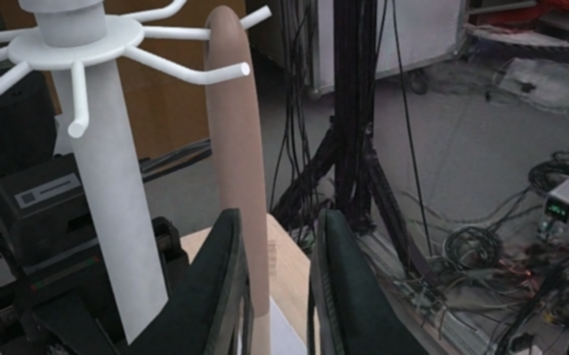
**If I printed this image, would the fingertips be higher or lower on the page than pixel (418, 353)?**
Higher

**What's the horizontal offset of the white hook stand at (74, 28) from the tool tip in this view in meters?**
Left: 0.057 m

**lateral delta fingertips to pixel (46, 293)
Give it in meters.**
Left: 0.111 m

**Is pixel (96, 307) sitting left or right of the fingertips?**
Left

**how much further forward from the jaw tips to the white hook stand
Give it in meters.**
0.071 m

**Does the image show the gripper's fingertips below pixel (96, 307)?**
No

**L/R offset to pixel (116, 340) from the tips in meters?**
Left: 0.088 m

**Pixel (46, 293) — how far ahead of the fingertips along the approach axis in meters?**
0.089 m

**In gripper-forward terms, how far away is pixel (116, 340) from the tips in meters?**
0.093 m

